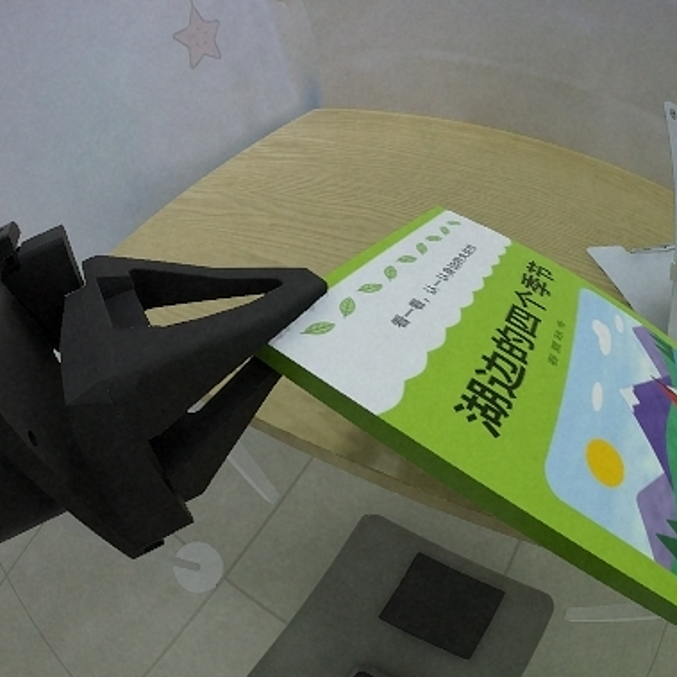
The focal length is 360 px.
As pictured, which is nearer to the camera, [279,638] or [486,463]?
[486,463]

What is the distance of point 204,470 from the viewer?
9.4 centimetres

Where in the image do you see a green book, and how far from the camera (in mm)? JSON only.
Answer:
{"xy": [563, 358], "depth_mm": 116}

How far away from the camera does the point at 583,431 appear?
93 mm

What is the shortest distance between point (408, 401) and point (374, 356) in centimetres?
1.7

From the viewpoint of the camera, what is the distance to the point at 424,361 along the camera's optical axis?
10.5 centimetres

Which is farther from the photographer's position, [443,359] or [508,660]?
[508,660]

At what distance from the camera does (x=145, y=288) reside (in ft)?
0.34

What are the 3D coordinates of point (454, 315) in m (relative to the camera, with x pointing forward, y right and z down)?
(0.124, 0.041, -0.008)

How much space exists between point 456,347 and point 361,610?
0.65 metres

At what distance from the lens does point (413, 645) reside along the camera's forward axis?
18.98 inches

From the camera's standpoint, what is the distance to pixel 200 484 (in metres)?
0.10

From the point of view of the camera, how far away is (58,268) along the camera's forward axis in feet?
0.26

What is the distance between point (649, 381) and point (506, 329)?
2.94 inches

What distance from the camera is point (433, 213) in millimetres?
191

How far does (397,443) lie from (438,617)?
655 millimetres

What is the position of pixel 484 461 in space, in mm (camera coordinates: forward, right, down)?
(83, 37, 30)
